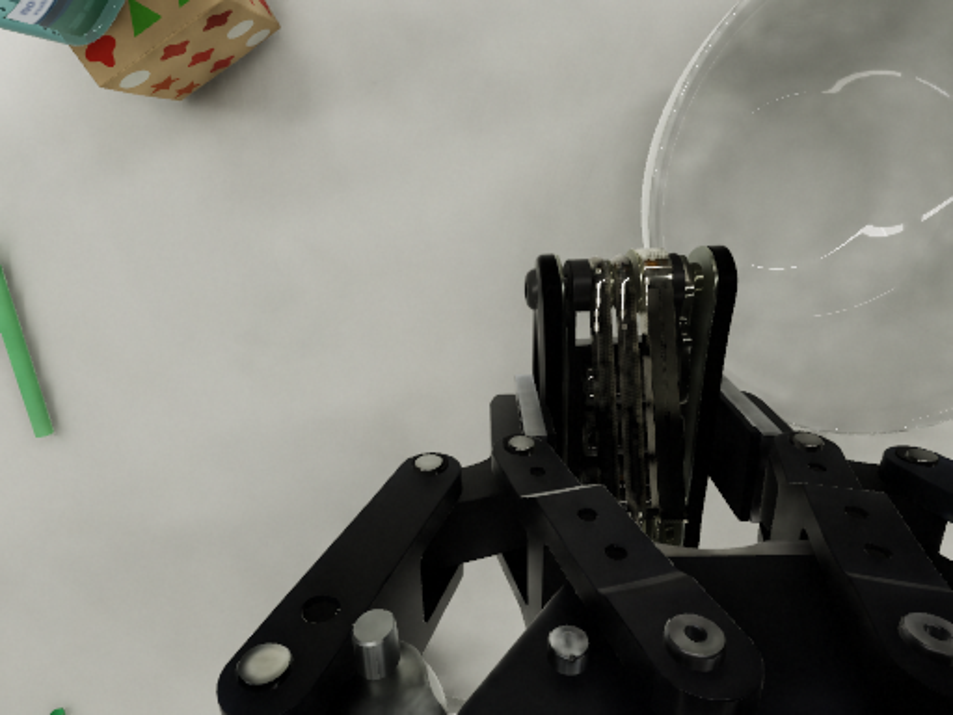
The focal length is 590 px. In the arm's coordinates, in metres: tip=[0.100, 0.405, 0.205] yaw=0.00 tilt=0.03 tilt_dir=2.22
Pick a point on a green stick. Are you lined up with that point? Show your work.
Green stick: at (19, 347)
Spot straight below the gripper: (563, 309)
Gap right in the picture ≈ -0.254 m
Gap up in the picture ≈ -0.014 m
Picture right, in the arm's axes = (cos(yaw), sin(yaw)) = (cos(0.00), sin(0.00)) = (1.000, 0.000)
Picture up, in the arm's axes = (-sin(yaw), cos(yaw)) = (0.000, 1.000)
Move = gap right × picture right + gap up × picture up = -0.254 × (1.000, 0.000) + (-0.014) × (0.000, 1.000) = (-0.254, -0.014) m
Target = tip + move = (0.100, 0.405) + (-0.254, -0.014) = (-0.154, 0.391) m
Distance to move = √((-0.254)² + (-0.014)²) = 0.254 m
Lined up (within 0.02 m)? 0.254 ≥ 0.02, so no
